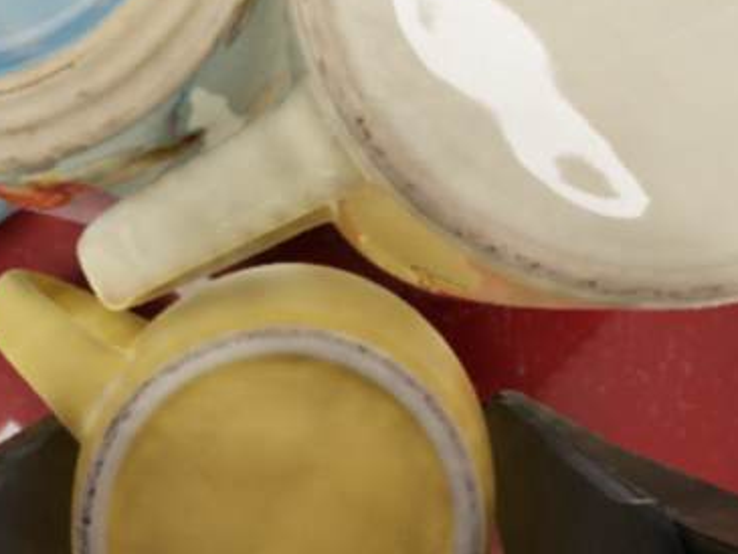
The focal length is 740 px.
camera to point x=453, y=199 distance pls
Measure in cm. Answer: 9.7
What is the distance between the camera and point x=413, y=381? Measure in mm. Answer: 103
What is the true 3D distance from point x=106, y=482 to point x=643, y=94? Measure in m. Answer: 0.090
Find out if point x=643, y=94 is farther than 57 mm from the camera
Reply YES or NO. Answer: YES.
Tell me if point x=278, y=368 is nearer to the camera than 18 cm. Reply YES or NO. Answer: YES.
